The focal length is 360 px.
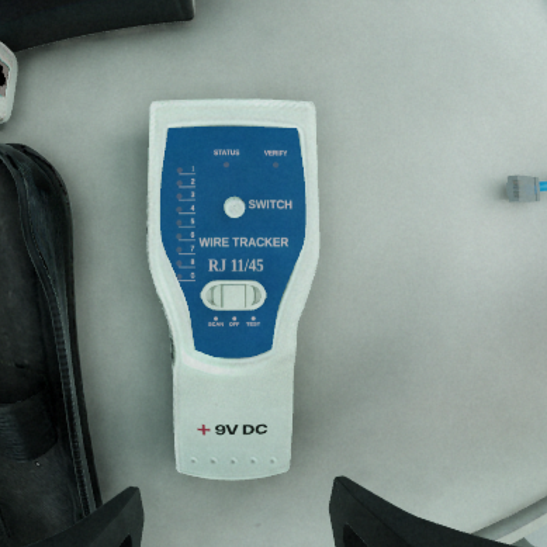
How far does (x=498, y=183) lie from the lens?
0.144 meters

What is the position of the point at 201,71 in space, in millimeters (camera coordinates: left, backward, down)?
(27, -124, -81)

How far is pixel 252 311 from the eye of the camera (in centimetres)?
10.5

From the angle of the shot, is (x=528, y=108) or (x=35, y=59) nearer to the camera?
(x=35, y=59)

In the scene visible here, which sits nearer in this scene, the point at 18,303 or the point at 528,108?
the point at 18,303

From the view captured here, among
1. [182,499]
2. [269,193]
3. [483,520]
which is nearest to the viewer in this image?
[269,193]

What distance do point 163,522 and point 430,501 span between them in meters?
0.137

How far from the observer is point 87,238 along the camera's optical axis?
0.403 feet

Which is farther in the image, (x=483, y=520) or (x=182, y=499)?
(x=483, y=520)

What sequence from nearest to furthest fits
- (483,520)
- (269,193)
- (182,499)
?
(269,193), (182,499), (483,520)

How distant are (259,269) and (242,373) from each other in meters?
0.033

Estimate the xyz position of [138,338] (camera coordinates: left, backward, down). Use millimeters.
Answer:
(51, -128, 25)

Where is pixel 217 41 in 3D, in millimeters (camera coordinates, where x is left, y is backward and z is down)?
(21, -123, -95)

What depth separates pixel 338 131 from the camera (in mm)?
132

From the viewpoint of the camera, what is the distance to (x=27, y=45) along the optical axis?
0.344ft

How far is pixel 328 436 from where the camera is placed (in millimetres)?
141

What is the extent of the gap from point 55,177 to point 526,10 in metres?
0.284

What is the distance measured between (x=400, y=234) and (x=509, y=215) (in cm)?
6.5

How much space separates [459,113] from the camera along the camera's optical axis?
13.9cm

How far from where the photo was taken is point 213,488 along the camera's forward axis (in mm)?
137

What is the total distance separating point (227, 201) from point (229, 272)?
0.067 feet

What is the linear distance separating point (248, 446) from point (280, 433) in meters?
0.012

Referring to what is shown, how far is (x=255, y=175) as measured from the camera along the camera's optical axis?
102mm
